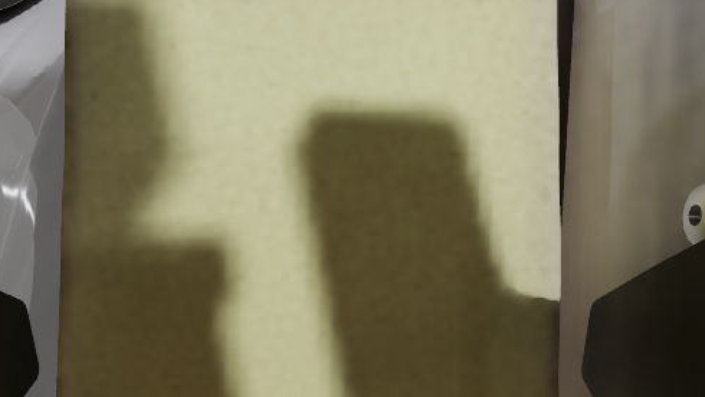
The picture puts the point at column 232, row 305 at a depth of 0.085 meters.
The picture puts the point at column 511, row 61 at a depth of 0.090 meters.
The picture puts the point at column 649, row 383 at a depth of 0.068 meters.
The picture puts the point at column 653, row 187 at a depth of 0.089 meters.
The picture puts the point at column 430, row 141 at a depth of 0.088 meters.
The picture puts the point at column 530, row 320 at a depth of 0.088 meters.
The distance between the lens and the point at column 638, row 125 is 0.094 meters.
